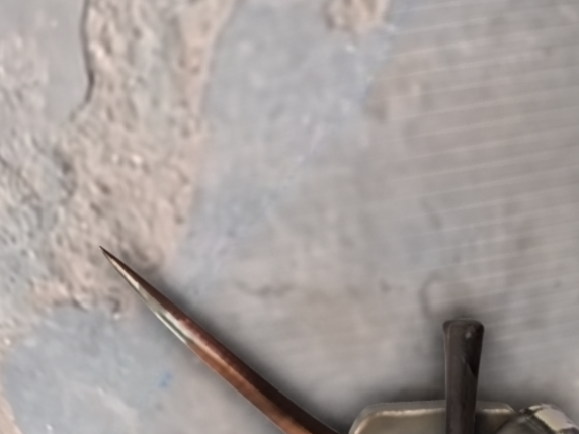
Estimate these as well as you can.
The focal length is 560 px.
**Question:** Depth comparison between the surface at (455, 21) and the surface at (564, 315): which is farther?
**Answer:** the surface at (564, 315)

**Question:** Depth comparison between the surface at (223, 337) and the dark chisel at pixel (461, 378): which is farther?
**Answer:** the surface at (223, 337)

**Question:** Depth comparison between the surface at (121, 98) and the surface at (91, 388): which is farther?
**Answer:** the surface at (91, 388)

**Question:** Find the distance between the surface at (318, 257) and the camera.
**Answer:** 17.4 cm

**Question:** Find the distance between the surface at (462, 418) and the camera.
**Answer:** 16.4 cm

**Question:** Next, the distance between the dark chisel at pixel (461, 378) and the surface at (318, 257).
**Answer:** 5.8 cm

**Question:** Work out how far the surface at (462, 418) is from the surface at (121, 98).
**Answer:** 14.6 cm

